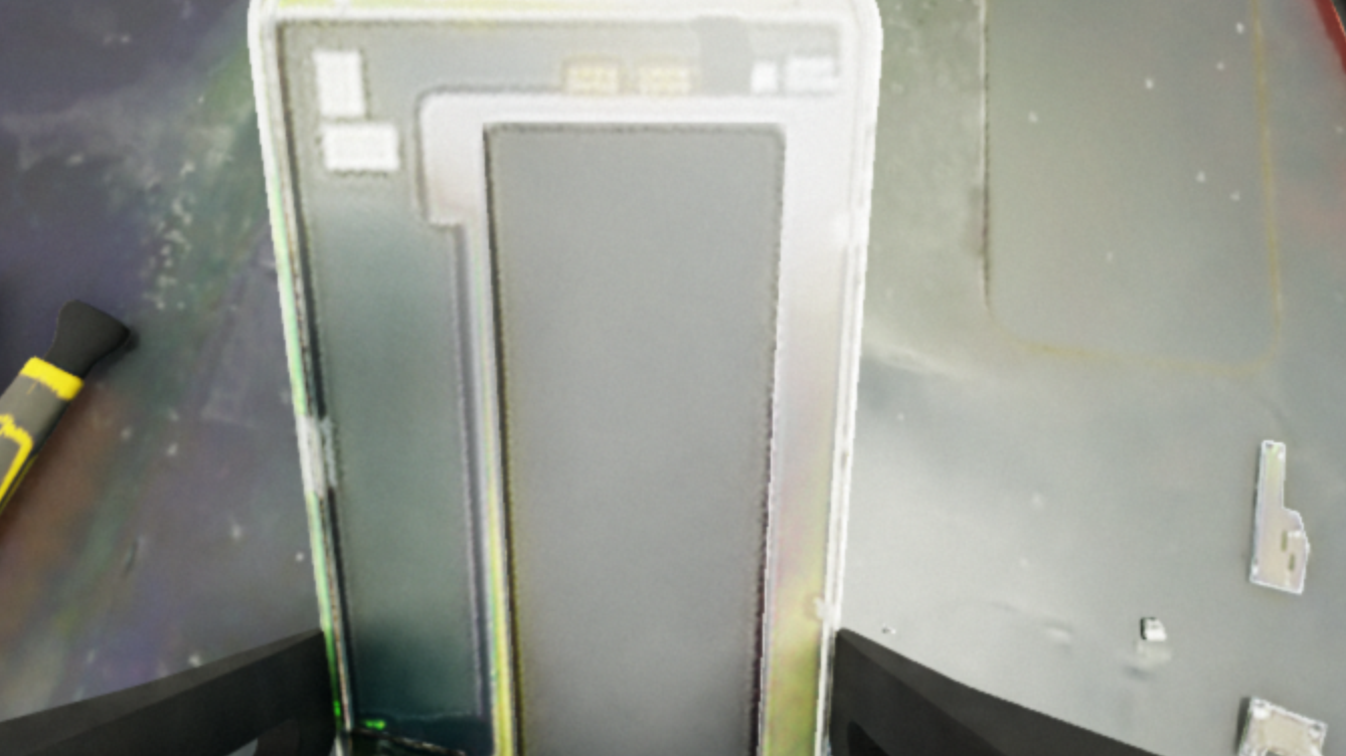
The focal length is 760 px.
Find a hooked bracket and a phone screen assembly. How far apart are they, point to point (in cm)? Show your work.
Hooked bracket: pixel (1268, 716), depth ≈ 18.3 cm
Phone screen assembly: pixel (518, 642), depth ≈ 11.3 cm
Offset in the image plane ≈ 17.1 cm
Depth offset = 18.3 − 11.3 = 7.0 cm
Total distance = √(offset in the image plane² + depth offset²) = √(17.1² + 7.0²) = 18.5 cm
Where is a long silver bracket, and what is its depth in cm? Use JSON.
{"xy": [1286, 572], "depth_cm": 19.1}
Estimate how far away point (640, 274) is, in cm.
9.9
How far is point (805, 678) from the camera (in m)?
0.115
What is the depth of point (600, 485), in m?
0.107
